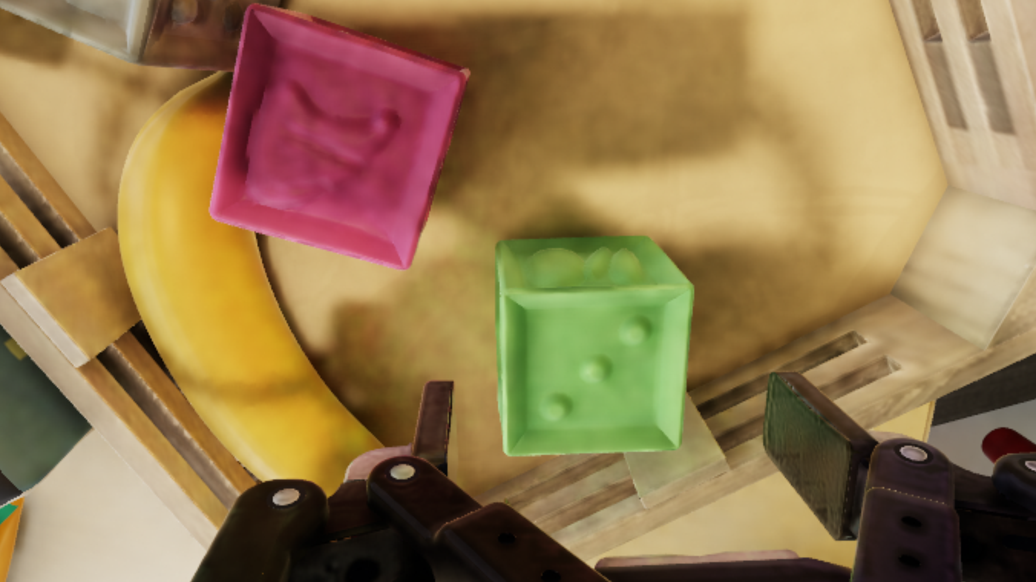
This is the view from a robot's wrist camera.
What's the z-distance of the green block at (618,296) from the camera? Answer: Looks like 18.4 centimetres.
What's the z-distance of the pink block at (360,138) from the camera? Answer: Looks like 16.8 centimetres.
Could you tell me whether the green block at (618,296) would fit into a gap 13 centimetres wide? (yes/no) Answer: yes
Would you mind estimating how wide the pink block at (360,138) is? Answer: Just about 5.3 centimetres.
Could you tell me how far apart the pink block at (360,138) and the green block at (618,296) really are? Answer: Estimated: 8.0 centimetres.
